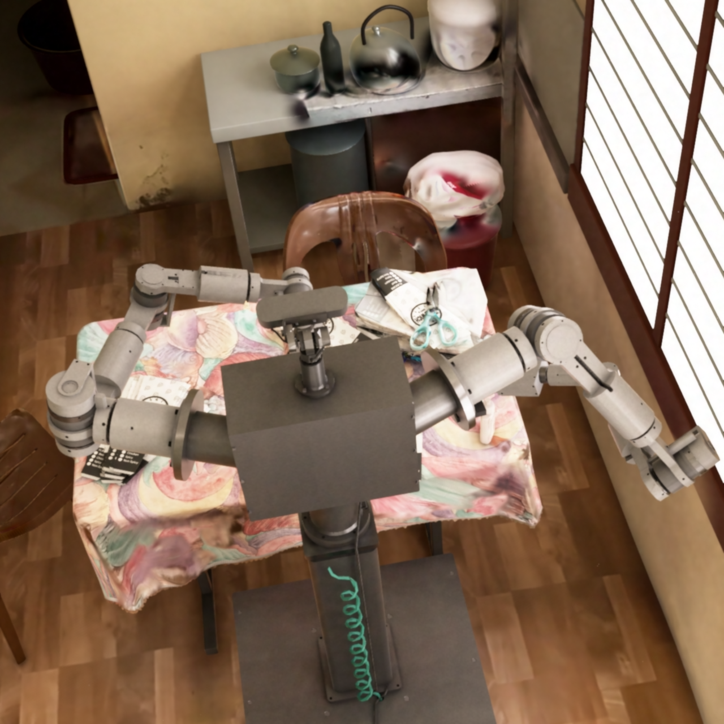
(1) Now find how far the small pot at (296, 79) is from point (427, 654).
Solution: around 6.4 feet
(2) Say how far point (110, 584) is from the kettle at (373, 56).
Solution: around 6.2 feet
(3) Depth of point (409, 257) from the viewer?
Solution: around 13.3 feet
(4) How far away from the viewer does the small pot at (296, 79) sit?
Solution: around 12.8 feet
